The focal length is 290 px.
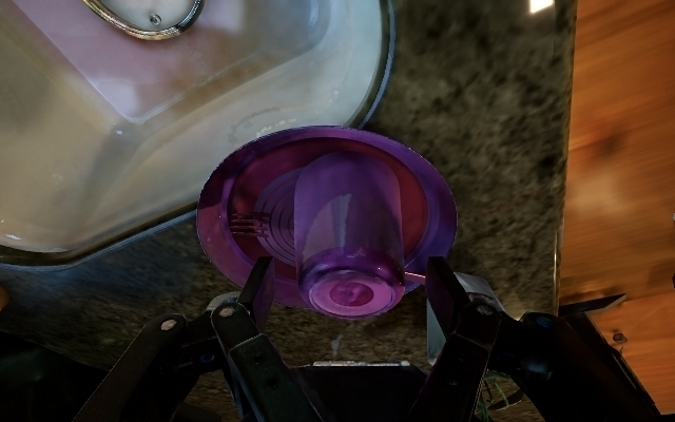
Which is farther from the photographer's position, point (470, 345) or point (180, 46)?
point (180, 46)

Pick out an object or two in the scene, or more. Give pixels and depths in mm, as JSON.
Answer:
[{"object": "purple container", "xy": [366, 281], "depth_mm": 143}]

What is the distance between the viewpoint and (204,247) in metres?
0.218

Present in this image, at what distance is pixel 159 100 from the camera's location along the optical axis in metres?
0.386

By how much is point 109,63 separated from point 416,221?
1.351 feet

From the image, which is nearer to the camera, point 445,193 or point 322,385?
point 322,385

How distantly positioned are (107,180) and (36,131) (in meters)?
0.085

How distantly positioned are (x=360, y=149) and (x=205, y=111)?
0.240m

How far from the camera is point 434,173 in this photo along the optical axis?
0.183 meters

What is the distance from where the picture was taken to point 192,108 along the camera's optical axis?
376 mm

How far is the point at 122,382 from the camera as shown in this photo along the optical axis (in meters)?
0.080

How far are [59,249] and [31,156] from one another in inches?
4.60

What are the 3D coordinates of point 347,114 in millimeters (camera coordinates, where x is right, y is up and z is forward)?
(7, 67, 201)

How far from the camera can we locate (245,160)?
0.190 meters

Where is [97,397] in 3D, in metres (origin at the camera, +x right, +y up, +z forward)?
(-0.063, -0.049, 0.076)

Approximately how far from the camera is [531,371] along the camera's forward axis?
0.102 m

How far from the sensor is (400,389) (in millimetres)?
81

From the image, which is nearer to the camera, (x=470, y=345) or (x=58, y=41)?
(x=470, y=345)
